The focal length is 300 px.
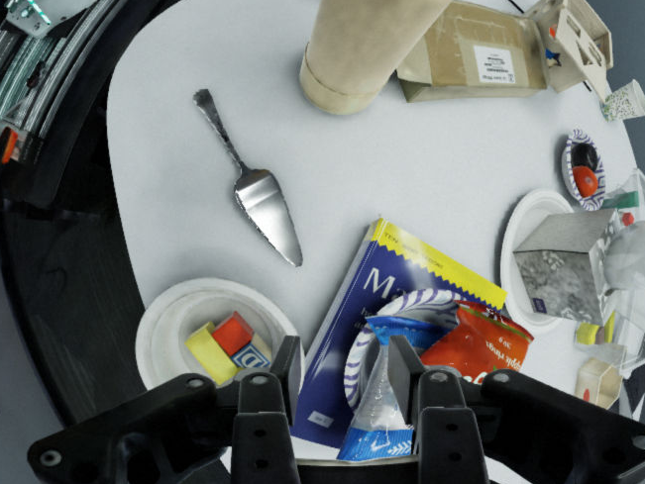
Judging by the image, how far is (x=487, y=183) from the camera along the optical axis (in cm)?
35.9

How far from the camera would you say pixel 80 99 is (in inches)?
10.11

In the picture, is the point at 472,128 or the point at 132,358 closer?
the point at 472,128

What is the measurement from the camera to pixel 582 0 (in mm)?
265

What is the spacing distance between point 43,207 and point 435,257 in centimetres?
46.0

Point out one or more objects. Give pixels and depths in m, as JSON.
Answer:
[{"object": "wooden box", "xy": [576, 28], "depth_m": 0.263}, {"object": "metal cake server", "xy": [265, 191], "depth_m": 0.296}, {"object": "white plate", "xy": [521, 227], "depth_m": 0.368}, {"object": "grey tissue box", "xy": [569, 243], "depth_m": 0.275}, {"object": "long yellow block", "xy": [217, 367], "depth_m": 0.265}]

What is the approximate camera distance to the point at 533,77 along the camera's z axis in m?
0.32

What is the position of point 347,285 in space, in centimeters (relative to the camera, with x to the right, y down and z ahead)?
(2.4, 4.2, 28.4)

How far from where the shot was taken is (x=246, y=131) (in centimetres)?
30.2

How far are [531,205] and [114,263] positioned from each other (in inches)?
49.58

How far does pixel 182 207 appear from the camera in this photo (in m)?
0.29

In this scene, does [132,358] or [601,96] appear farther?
[132,358]

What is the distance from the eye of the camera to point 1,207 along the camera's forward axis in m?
0.22

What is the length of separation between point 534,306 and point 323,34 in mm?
448

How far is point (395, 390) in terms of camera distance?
0.11m

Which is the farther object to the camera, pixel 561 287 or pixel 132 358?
pixel 132 358

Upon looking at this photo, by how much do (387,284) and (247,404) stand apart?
0.756 feet

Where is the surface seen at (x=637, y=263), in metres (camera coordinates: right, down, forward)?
(0.348, 0.032, 0.199)
